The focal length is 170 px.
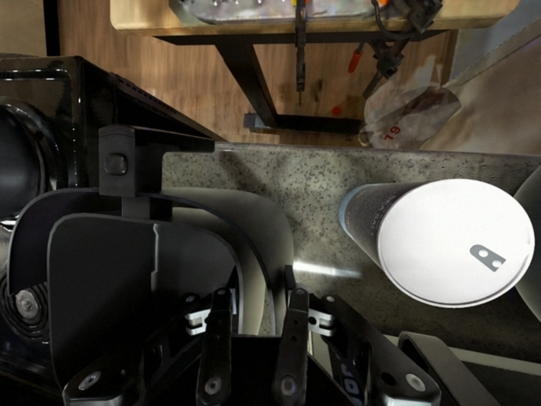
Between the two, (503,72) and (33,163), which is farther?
(503,72)

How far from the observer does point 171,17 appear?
320mm

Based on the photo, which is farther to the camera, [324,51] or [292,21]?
[324,51]

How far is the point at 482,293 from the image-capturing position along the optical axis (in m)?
0.111

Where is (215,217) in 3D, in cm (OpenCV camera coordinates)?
(-6.0, 1.6, 18.5)

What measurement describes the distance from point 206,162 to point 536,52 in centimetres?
85.4

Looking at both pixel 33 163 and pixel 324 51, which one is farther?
pixel 324 51

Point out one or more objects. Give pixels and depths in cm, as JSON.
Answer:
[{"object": "white plastic bag", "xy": [427, 116], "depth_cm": 66.7}, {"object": "canister", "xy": [443, 250], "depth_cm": 11.3}]

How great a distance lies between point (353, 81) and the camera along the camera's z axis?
993 mm

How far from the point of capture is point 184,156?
0.288 m

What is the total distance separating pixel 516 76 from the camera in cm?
46.5

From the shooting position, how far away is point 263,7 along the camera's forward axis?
0.284 m

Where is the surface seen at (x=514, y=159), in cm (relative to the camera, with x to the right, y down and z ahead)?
(30.3, -5.4, 21.0)

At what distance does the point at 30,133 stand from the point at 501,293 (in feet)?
1.837

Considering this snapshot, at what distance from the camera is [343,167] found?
245 mm

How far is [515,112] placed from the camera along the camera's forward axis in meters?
0.460

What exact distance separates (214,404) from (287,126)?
1.079m

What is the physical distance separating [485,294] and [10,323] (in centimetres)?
67.9
